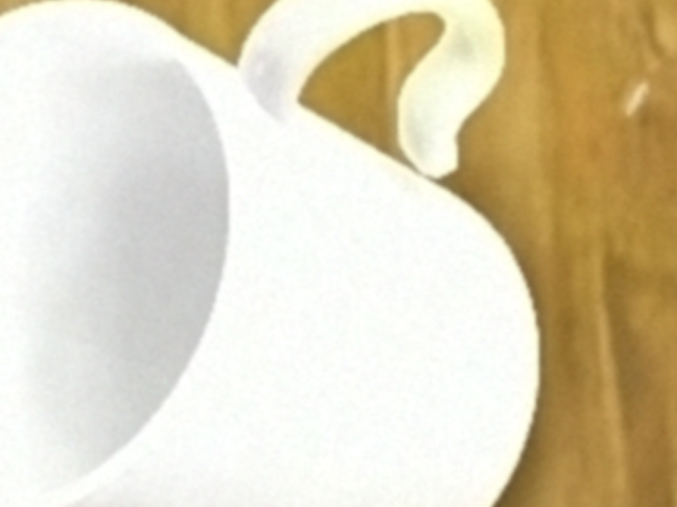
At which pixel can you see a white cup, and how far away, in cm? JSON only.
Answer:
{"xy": [130, 214], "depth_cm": 51.5}

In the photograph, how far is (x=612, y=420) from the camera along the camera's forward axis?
498 millimetres

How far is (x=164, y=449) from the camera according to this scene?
17.35 inches

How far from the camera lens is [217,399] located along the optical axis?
0.441m

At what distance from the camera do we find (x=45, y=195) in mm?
502

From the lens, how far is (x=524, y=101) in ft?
1.710

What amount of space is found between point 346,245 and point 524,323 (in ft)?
0.162

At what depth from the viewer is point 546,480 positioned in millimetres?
502

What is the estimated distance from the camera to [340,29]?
45.1 cm

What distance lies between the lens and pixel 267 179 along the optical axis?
17.55 inches

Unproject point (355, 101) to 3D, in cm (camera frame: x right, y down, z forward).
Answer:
(0.3, -2.4, 54.0)

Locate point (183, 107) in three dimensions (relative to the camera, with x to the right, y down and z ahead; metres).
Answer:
(-0.022, -0.021, 0.496)
